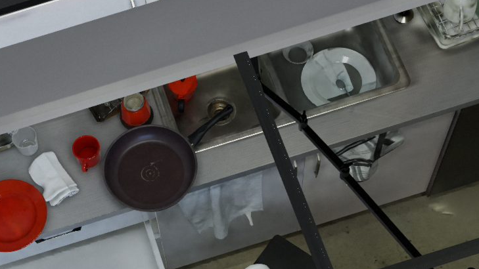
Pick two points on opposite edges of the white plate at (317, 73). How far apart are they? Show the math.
Physical size ≈ 25.6 cm
Edges: (301, 83), (369, 62)
Size in the image = √((369 - 301)² + (83 - 62)²) = 71 px
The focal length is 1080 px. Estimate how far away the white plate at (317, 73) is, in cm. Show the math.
Depth = focal length · physical size / size in the image = 1080 · 25.6 / 71 = 389.4 cm
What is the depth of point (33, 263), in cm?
391.7
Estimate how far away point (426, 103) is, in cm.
360.6
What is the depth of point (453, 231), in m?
4.380
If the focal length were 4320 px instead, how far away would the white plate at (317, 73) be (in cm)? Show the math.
Depth = focal length · physical size / size in the image = 4320 · 25.6 / 71 = 1557.6 cm
